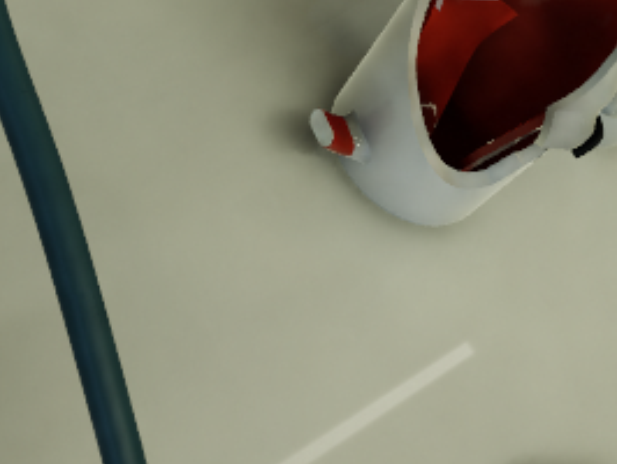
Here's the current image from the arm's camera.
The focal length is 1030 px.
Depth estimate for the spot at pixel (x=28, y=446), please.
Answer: It's about 314 mm away.
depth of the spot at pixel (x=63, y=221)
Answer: Depth: 195 mm.
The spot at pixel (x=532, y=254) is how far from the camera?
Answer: 454 mm.
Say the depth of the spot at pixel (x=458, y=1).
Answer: Around 406 mm.
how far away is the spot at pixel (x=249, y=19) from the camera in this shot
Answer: 446 mm from the camera.
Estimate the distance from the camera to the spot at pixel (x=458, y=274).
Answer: That's 428 mm.
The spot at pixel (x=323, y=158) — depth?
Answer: Roughly 426 mm from the viewpoint.
